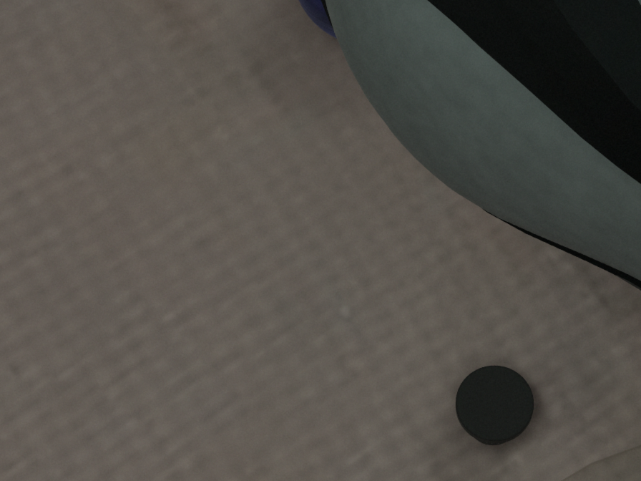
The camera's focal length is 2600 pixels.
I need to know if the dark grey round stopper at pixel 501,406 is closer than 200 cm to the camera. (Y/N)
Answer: Y
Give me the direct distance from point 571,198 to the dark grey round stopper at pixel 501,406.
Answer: 56.1 cm
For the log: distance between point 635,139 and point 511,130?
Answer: 3.0 cm
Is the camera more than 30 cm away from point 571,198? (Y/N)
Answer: Y
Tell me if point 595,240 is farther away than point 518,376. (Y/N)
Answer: N
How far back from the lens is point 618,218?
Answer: 44.8 cm
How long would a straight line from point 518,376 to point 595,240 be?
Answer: 55.6 cm
